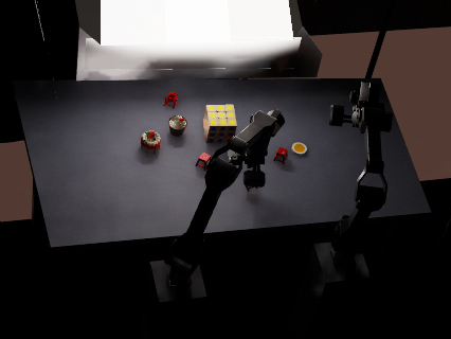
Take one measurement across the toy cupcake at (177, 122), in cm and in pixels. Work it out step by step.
True size ≈ 6.5 cm
Endpoints: (177, 115), (177, 136)
Size in the image = 136 - 115 = 21 px
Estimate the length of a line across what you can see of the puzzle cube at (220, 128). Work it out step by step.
True size ≈ 11.8 cm
Endpoints: (220, 105), (220, 143)
Size in the image = 143 - 105 = 38 px
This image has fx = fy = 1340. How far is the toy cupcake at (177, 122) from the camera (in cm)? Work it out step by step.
Depth = focal length * true size / size in the image = 1340 * 6.5 / 21 = 414.8 cm
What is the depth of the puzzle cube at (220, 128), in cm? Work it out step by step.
Depth = focal length * true size / size in the image = 1340 * 11.8 / 38 = 416.1 cm
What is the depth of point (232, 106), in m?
4.206
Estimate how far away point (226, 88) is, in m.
4.367
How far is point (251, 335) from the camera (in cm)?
468.5
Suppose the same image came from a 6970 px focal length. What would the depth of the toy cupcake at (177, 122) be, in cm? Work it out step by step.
Depth = focal length * true size / size in the image = 6970 * 6.5 / 21 = 2157.4 cm
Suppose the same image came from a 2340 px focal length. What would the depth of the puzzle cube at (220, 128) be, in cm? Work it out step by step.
Depth = focal length * true size / size in the image = 2340 * 11.8 / 38 = 726.6 cm
